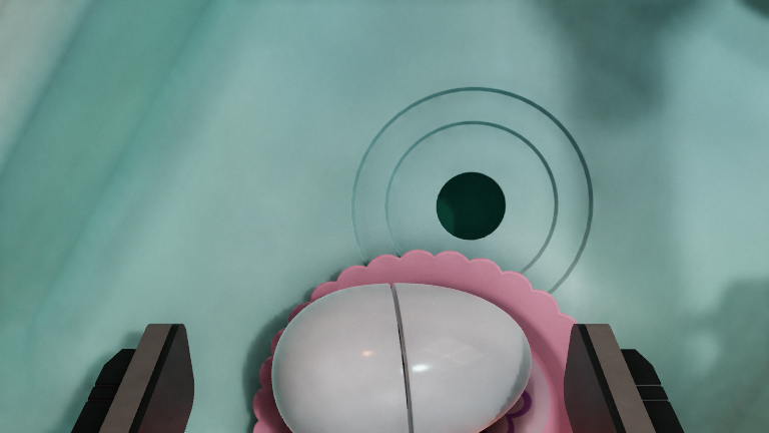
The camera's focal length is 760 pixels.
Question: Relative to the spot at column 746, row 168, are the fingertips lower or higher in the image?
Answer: Lower.

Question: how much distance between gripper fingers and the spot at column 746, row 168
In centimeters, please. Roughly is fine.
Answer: 10 centimeters.

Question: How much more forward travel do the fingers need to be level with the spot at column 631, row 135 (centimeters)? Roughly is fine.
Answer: 5 centimeters.

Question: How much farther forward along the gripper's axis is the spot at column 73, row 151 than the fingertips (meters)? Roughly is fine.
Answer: 0.02 meters.

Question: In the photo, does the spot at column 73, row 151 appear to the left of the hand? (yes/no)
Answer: Yes.

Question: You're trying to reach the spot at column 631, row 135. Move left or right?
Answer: Right.

